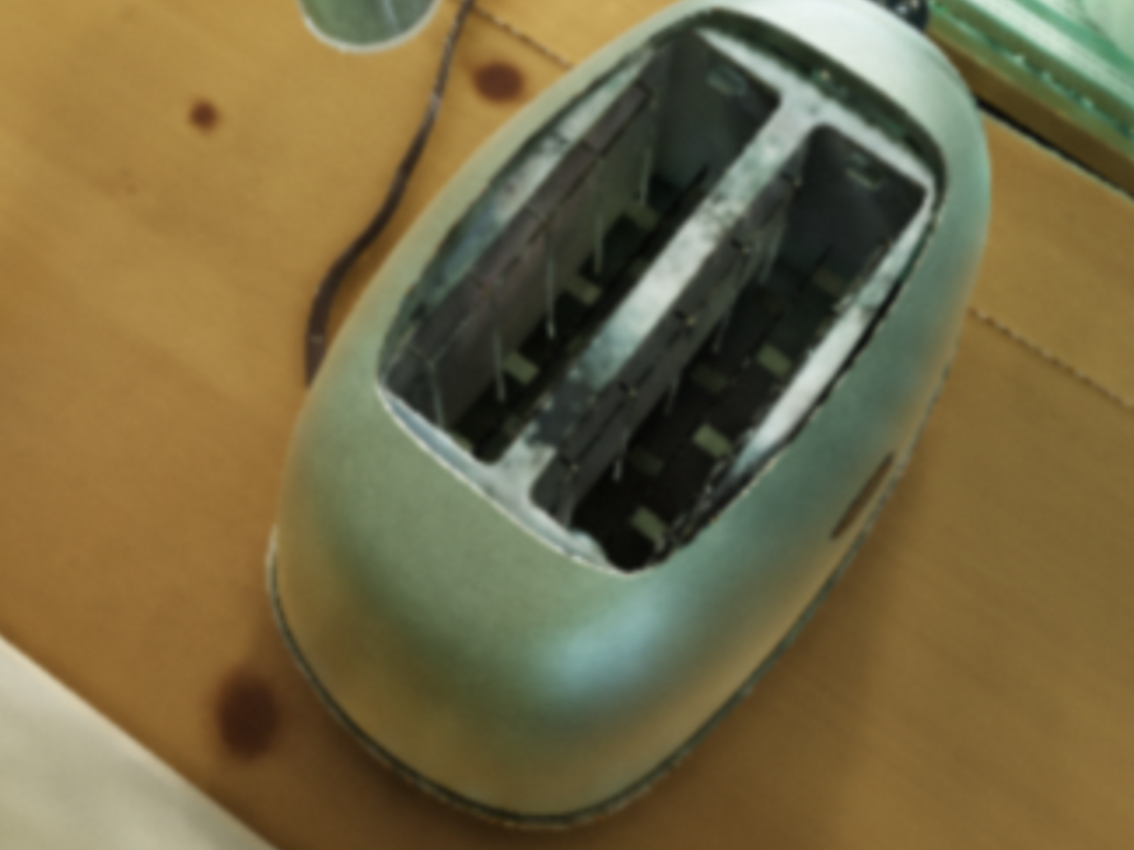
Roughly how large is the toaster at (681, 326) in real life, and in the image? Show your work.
Physical size ≈ 29.0 cm
Edge pixels: (366, 747), (927, 0)
Size in pixels = √((927 − 366)² + (747 − 0)²) = 934 px
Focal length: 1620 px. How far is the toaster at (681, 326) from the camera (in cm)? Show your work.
Distance from the camera = focal length × physical size ÷ size in pixels = 1620 × 29.0 ÷ 934 = 50.3 cm
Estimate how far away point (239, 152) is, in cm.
65.8
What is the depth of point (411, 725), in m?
0.47
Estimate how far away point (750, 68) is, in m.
0.48
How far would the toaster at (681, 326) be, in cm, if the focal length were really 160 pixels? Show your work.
Distance from the camera = focal length × physical size ÷ size in pixels = 160 × 29.0 ÷ 934 = 5.0 cm
